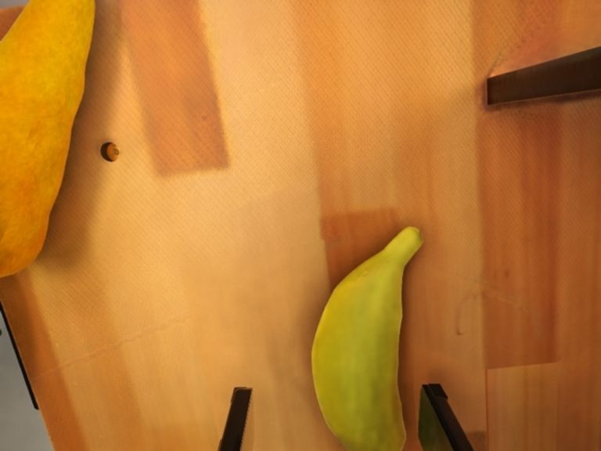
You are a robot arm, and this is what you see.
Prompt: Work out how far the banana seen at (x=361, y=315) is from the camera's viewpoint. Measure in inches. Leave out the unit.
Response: 5.1

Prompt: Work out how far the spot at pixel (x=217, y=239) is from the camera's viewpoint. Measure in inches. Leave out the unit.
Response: 5.9

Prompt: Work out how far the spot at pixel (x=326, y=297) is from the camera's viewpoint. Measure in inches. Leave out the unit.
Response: 6.1

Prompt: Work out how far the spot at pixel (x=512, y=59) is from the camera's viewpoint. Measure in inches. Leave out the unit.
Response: 5.2

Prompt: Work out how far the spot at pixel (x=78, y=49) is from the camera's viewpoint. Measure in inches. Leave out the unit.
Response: 4.7

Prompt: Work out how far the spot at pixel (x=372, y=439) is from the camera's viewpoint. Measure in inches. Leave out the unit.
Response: 5.5

